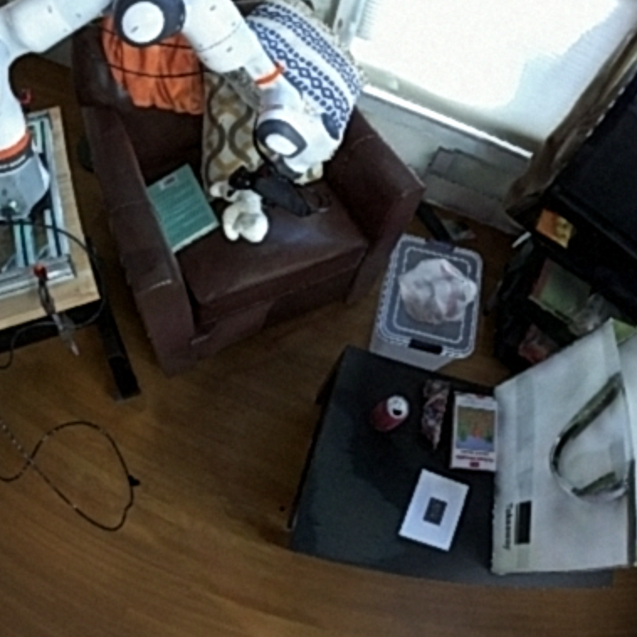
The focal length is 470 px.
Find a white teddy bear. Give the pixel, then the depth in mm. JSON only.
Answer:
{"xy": [234, 215], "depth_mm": 1170}

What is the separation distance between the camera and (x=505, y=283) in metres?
1.651

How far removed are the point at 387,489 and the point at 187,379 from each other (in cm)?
80.1

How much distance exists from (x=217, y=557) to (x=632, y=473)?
1.179m

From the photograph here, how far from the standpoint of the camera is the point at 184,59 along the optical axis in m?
1.181

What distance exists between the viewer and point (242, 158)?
4.188ft

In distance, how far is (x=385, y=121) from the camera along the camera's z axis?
1879 mm

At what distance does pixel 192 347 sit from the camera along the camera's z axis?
142.7 cm

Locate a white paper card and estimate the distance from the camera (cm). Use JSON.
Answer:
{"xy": [426, 518], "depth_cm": 109.1}

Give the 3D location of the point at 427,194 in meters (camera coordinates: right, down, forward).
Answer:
(0.520, -0.586, 2.156)

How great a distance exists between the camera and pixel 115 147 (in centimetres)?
116.5

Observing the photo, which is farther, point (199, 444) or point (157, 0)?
point (199, 444)

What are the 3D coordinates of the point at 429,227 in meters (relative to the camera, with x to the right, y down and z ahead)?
(0.506, -0.408, 2.092)

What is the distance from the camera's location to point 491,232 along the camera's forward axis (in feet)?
7.169

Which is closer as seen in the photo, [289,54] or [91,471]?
[289,54]

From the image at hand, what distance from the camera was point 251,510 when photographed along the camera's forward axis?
1.456 m

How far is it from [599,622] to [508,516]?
0.981m

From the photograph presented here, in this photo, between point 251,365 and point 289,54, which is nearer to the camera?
point 289,54

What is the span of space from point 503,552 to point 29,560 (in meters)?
1.366
